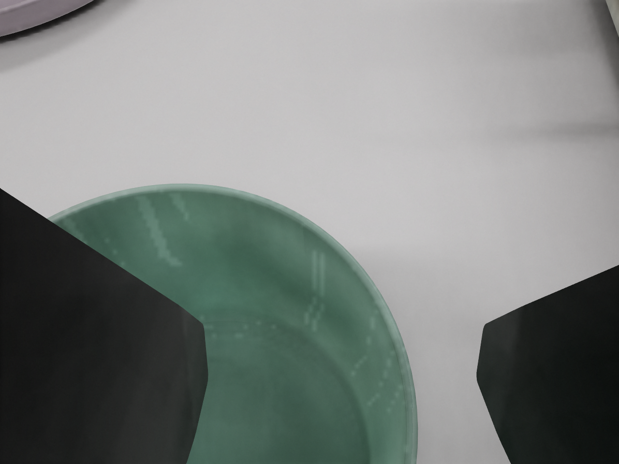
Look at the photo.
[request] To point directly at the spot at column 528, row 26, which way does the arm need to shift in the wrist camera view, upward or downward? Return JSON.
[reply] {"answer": "up"}
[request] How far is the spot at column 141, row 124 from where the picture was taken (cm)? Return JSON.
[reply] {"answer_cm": 28.6}
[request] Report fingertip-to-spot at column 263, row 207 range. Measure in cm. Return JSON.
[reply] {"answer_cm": 6.7}
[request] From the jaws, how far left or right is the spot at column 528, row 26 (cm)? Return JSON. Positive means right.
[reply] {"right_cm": 10.4}
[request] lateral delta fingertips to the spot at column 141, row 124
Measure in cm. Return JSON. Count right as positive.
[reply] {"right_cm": -8.6}
